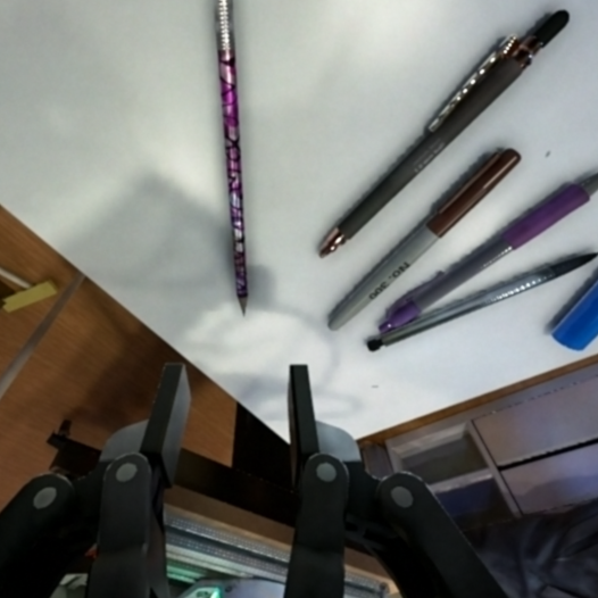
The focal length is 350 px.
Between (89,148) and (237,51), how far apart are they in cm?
8.7

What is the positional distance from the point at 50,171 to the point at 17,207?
3.3cm

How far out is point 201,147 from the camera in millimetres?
176

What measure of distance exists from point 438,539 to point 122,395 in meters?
1.53

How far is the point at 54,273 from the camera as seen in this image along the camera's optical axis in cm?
100.9

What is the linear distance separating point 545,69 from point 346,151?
90 millimetres

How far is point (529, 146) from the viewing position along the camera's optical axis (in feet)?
0.63

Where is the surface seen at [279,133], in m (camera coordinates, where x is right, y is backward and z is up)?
(-0.012, -0.177, 0.081)

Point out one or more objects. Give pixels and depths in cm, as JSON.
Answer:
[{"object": "thin pencil", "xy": [224, 44], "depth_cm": 14.8}, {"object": "grey marker", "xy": [393, 270], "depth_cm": 21.5}, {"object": "thin dark grey pen", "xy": [498, 295], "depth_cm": 23.7}, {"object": "dark grey writing utensil", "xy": [470, 104], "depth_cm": 17.0}]

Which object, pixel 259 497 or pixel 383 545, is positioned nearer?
pixel 383 545

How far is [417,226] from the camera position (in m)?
0.21

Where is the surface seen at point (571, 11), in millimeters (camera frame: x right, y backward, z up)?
(109, -163, 117)

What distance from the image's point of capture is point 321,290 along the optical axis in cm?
23.4

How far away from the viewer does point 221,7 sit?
141 millimetres

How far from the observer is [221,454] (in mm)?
1654

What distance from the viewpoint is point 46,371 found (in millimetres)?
1246

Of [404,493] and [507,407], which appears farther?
[507,407]

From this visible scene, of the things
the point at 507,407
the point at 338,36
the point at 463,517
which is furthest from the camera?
the point at 507,407
